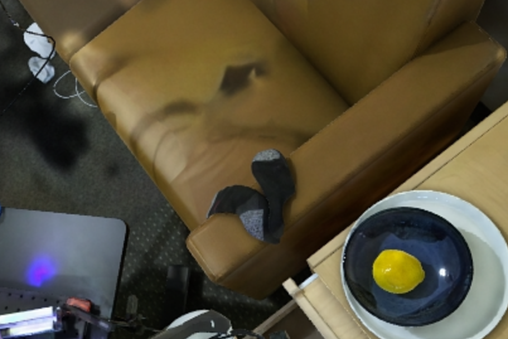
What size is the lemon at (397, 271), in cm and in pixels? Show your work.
True size ≈ 7.7 cm
Opposite edges: (373, 271), (424, 271)
Size in the image = 424 - 373 = 51 px
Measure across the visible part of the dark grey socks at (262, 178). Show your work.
True size ≈ 15.4 cm
Opposite edges: (244, 225), (274, 149)
Size in the image = √((274 - 244)² + (225 - 149)²) = 82 px
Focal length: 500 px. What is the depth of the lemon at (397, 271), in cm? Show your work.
Distance = focal length × true size / size in the image = 500 × 7.7 / 51 = 75.5 cm
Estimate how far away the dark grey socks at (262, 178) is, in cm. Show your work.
Distance = focal length × true size / size in the image = 500 × 15.4 / 82 = 93.9 cm
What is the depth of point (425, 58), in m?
0.948
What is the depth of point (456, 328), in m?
0.788
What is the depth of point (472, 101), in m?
1.061
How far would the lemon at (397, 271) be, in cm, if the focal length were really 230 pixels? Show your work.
Distance = focal length × true size / size in the image = 230 × 7.7 / 51 = 34.7 cm
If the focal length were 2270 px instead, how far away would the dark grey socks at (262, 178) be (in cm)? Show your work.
Distance = focal length × true size / size in the image = 2270 × 15.4 / 82 = 426.3 cm
